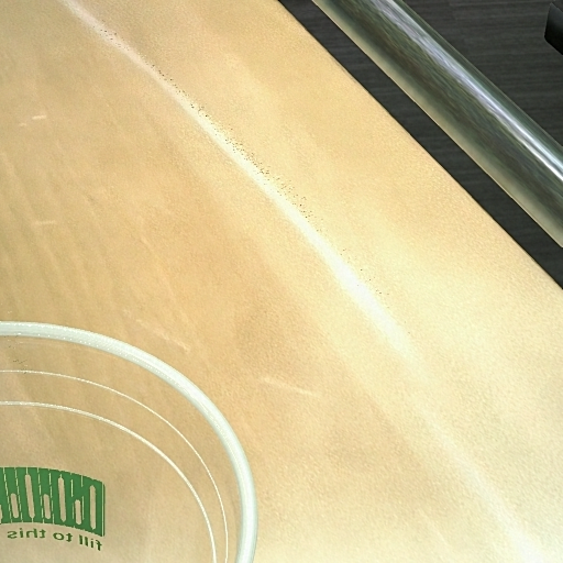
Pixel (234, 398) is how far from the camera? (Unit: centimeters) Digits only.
41.2

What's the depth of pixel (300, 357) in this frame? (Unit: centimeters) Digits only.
42.4

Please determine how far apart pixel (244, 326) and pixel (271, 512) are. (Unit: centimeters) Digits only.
7.0

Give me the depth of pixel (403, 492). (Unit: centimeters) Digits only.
38.8

